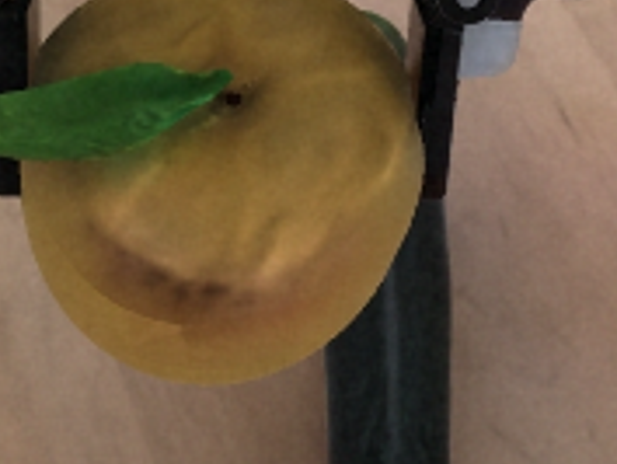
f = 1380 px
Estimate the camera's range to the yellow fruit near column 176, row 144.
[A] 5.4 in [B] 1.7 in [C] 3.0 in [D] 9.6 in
[D]
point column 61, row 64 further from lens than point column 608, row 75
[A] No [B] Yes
[A]
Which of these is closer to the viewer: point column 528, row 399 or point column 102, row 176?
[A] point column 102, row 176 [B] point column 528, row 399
[A]
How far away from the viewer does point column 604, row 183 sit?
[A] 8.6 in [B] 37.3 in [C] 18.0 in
[C]
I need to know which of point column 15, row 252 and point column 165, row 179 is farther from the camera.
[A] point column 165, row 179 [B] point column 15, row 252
[B]
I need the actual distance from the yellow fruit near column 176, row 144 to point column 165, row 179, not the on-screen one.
0.3 in
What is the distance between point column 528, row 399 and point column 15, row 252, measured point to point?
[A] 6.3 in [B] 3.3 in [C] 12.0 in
[A]
